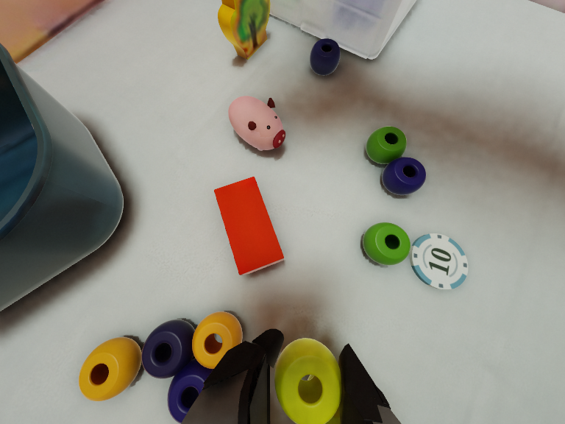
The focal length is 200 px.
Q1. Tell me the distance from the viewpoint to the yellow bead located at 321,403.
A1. 8 cm

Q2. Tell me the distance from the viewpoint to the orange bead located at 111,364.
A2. 11 cm

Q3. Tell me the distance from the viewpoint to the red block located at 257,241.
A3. 12 cm

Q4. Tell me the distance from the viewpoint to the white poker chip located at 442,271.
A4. 14 cm

